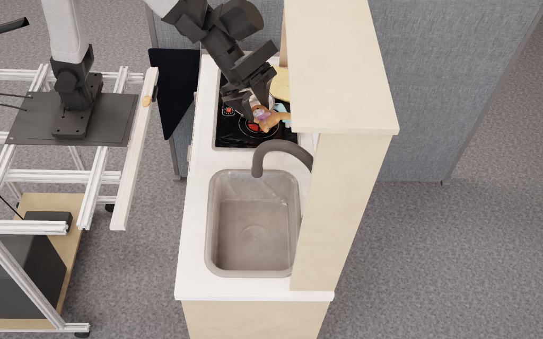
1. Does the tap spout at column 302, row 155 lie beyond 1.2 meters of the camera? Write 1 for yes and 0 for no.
0
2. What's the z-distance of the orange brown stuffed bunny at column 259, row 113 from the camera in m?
0.98 meters.
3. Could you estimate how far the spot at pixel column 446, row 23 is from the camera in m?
1.26 meters.
